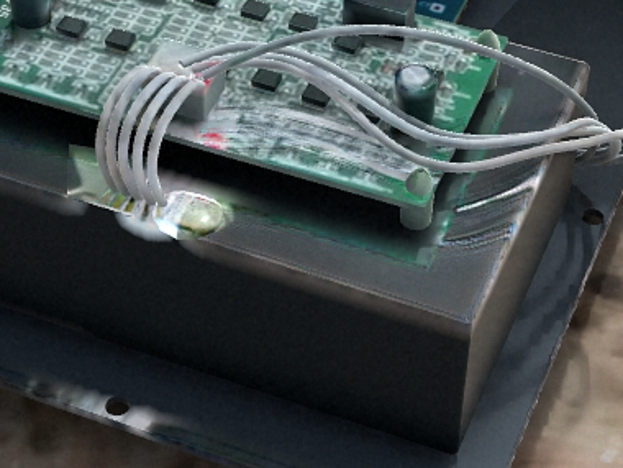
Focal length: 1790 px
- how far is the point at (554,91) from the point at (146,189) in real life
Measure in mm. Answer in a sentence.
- The vector from the point at (146,189) to the point at (554,91) has a length of 87 millimeters.
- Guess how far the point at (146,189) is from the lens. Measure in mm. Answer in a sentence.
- The point at (146,189) has a depth from the camera of 331 millimeters.
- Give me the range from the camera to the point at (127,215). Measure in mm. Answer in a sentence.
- Measured from the camera, the point at (127,215) is 334 millimeters away.
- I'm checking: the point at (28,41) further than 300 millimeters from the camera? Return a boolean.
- True
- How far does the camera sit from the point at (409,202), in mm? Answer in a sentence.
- Looking through the camera, the point at (409,202) is about 324 millimeters away.
